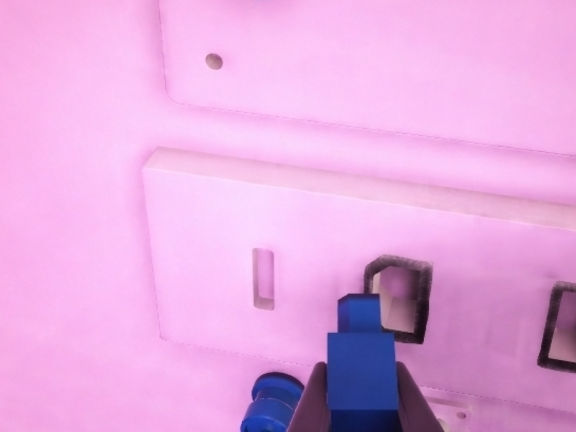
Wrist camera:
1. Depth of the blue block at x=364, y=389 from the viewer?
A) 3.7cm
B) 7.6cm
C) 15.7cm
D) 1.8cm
C) 15.7cm
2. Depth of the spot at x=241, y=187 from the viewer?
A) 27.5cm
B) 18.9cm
B) 18.9cm
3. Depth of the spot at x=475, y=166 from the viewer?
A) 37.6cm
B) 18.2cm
B) 18.2cm
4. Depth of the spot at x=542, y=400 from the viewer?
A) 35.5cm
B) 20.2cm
B) 20.2cm
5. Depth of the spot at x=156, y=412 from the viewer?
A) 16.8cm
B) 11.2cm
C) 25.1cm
C) 25.1cm
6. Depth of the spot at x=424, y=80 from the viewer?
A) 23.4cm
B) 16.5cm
B) 16.5cm
